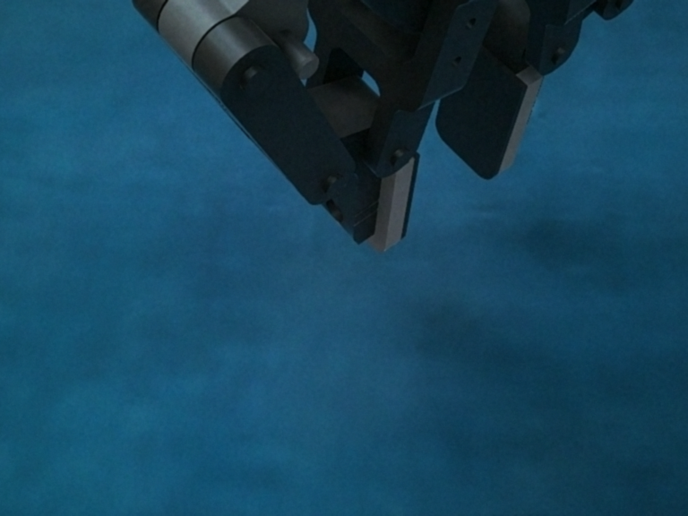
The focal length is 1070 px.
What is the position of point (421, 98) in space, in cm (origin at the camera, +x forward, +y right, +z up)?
(19.6, 1.4, 2.9)

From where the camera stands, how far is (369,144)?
21.5 centimetres

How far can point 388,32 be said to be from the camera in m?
0.203

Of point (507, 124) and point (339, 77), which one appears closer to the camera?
point (339, 77)

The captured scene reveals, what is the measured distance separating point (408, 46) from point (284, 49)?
37mm

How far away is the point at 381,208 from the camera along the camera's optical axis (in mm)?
244

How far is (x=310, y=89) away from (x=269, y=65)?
5.2 cm

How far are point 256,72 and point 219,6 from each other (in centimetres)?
1.2

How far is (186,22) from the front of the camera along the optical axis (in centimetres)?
16.2

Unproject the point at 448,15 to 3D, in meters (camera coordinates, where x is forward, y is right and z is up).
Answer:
(0.182, 0.018, 0.041)

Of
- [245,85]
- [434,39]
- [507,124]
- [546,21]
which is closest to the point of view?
[245,85]

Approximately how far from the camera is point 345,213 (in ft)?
0.799

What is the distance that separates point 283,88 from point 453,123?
0.105 meters

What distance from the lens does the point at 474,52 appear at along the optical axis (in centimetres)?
19.6

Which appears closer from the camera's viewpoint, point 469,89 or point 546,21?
point 546,21

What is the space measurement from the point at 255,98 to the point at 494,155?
107 mm

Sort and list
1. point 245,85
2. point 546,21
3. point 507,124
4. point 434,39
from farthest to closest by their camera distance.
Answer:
point 507,124
point 546,21
point 434,39
point 245,85

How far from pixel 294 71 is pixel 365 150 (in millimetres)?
49

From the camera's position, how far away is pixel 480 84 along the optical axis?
9.93 inches

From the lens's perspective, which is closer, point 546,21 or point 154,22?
point 154,22

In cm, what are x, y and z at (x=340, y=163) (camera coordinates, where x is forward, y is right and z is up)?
(20.4, -0.1, 1.8)

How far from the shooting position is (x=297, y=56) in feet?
0.561

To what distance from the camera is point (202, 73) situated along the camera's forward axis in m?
0.162
